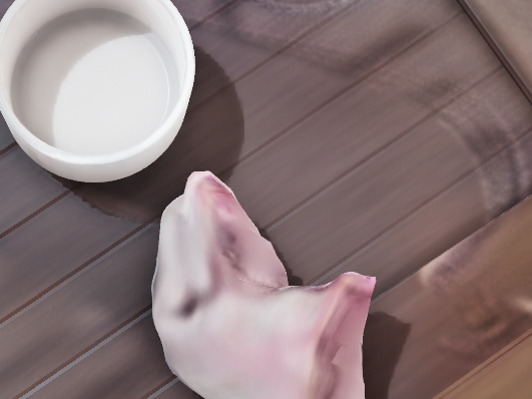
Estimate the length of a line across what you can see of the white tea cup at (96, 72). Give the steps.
Real span ~ 7.6 cm
Edge pixels: (4, 116), (187, 29)
Apparent span = sqrt((187 - 4)**2 + (116 - 29)**2) = 203 px
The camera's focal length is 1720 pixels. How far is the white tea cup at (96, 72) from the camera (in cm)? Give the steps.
Distance = focal length * real span / apparent span = 1720 * 7.6 / 203 = 64.4 cm
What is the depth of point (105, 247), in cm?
68.5
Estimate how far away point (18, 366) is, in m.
0.67
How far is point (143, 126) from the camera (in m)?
0.69
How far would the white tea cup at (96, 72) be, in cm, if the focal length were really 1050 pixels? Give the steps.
Distance = focal length * real span / apparent span = 1050 * 7.6 / 203 = 39.3 cm
